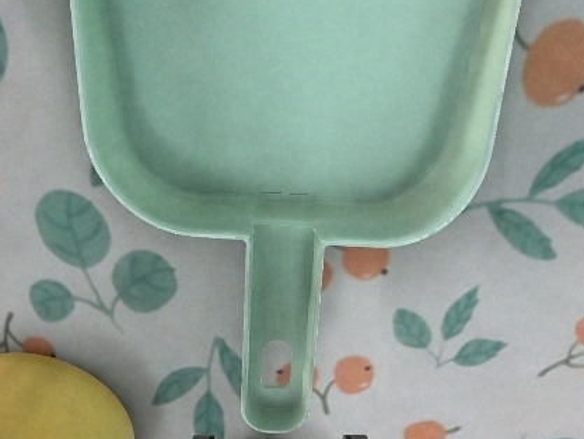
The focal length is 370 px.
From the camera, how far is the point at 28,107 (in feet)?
0.45

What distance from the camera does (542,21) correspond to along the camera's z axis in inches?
5.58

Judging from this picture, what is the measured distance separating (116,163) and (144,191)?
13 mm

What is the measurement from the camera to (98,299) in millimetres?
165

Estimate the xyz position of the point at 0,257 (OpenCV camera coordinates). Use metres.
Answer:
(-0.129, 0.017, 0.156)

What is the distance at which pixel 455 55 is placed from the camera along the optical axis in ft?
0.46

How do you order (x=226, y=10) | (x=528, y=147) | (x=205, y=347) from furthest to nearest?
(x=205, y=347), (x=528, y=147), (x=226, y=10)

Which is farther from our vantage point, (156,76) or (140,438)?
(140,438)

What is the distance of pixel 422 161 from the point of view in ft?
0.50

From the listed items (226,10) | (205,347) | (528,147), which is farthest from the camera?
(205,347)

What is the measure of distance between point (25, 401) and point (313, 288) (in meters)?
0.13

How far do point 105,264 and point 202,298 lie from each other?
45 millimetres

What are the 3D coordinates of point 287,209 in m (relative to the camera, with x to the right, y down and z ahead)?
(-0.002, -0.003, 0.146)

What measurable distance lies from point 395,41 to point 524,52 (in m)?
0.05

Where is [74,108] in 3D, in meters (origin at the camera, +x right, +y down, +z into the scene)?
(-0.083, -0.042, 0.139)

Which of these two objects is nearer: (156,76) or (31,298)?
(156,76)

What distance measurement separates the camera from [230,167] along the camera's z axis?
0.15 meters

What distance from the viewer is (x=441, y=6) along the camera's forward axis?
0.443ft

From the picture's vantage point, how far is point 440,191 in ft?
0.46

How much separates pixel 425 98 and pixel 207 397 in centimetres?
17.1

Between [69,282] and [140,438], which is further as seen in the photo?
[140,438]

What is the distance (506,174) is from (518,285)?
0.05 meters

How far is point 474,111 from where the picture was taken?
136mm
